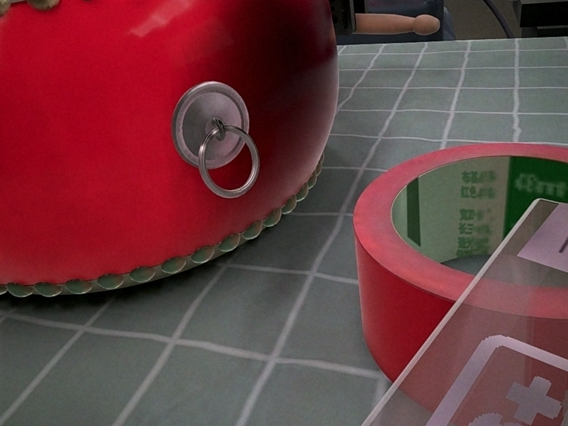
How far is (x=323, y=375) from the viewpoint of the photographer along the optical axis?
0.604 feet

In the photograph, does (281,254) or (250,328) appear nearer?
(250,328)

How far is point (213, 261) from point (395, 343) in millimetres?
107

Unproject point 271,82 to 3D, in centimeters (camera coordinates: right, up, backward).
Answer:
(-0.5, 4.9, -21.0)

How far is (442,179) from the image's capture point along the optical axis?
0.689 ft

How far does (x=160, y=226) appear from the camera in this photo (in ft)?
0.67

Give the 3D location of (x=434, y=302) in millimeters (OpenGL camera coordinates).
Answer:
(39, -23, -146)

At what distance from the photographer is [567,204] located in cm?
10.3

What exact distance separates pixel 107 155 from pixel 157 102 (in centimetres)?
2.4

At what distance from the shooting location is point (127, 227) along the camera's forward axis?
200 millimetres

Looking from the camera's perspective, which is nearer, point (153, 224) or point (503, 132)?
point (153, 224)

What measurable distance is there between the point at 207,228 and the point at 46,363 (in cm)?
7.6

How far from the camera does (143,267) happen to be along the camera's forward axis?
0.725 ft

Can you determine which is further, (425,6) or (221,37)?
(425,6)

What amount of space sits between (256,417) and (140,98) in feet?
0.35

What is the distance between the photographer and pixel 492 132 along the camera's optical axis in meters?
0.34

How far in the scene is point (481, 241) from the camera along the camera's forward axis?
22.9 cm

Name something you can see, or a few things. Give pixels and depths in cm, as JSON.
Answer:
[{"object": "wooden drumstick", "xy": [386, 20], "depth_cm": 42.5}]
